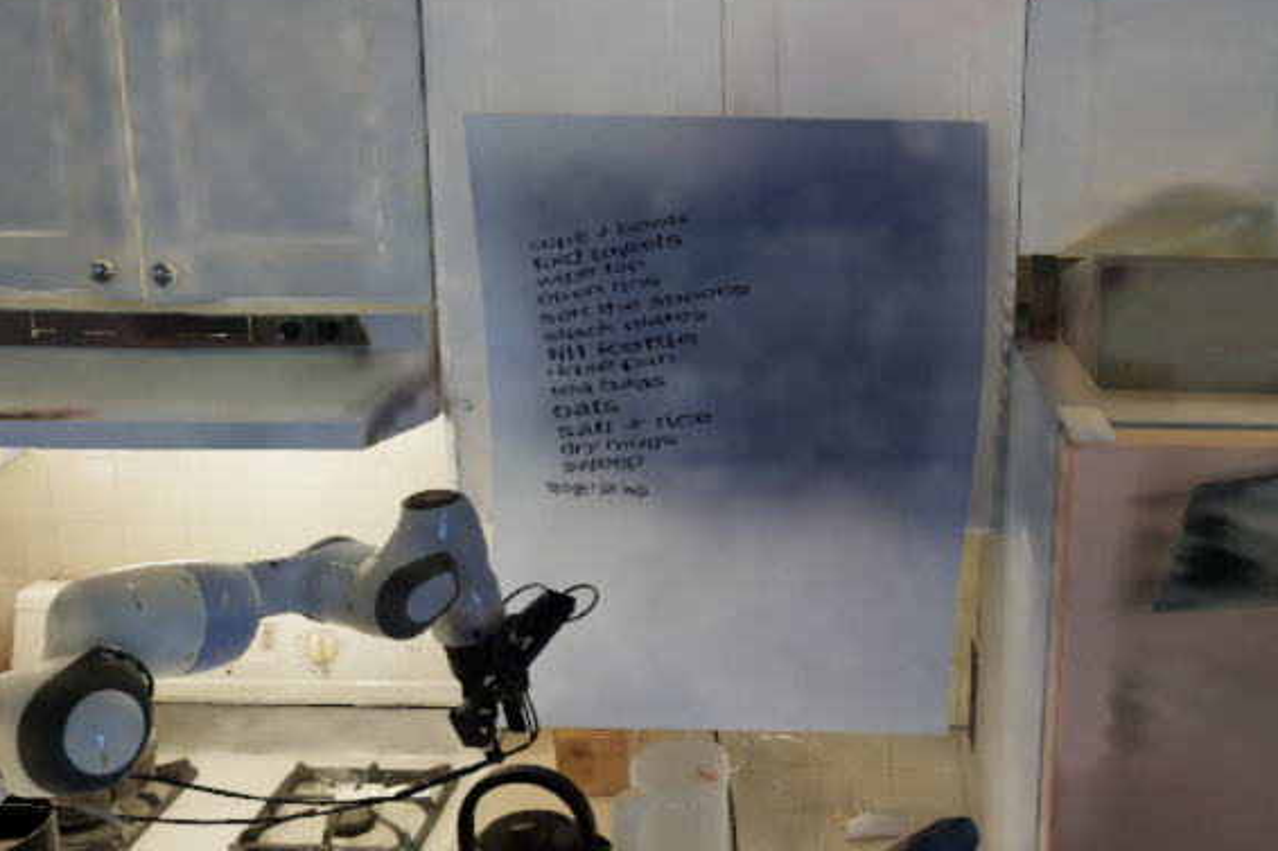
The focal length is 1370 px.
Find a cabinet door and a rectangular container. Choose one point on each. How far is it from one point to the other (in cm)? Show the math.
Cabinet door: at (294, 80), depth: about 173.1 cm
Rectangular container: at (1252, 323), depth: about 145.4 cm
Difference across the image: about 116.9 cm
Depth difference = 173.1 - 145.4 = 27.7 cm
Total distance = sqrt(difference across the image^2 + depth difference^2) = sqrt(116.9^2 + 27.7^2) = 120.1 cm
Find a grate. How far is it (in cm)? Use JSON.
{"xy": [303, 770], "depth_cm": 209.7}
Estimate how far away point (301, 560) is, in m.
1.515
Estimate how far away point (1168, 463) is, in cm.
127.4
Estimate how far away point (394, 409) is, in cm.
174.1
